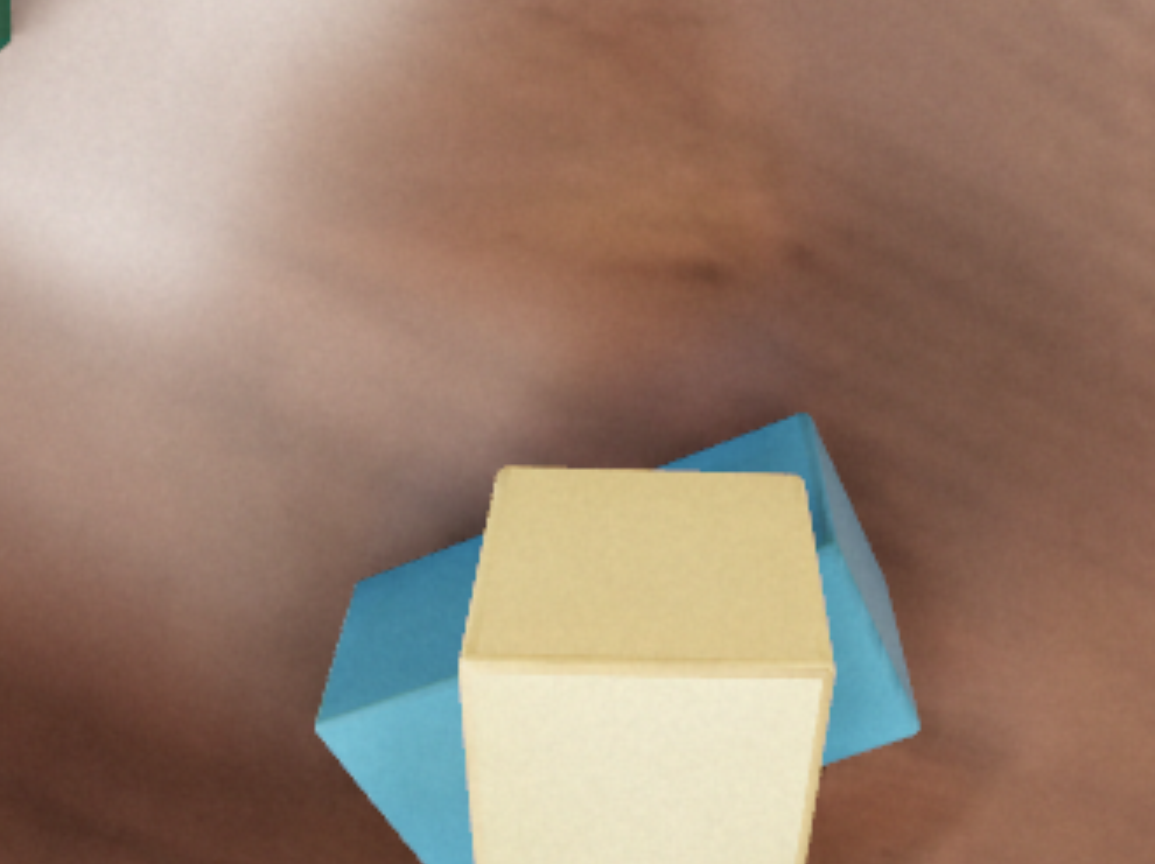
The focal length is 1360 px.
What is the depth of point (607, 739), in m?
0.103
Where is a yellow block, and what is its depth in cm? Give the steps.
Pixel: (586, 599)
Edge pixels: (469, 778), (818, 787)
Size in pixels = √((818 − 469)² + (787 − 778)²) = 349 px
Actual size ≈ 2.8 cm
Distance from the camera = focal length × actual size ÷ size in pixels = 1360 × 2.8 ÷ 349 = 10.9 cm
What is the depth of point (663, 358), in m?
0.147
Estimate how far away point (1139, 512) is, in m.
0.159
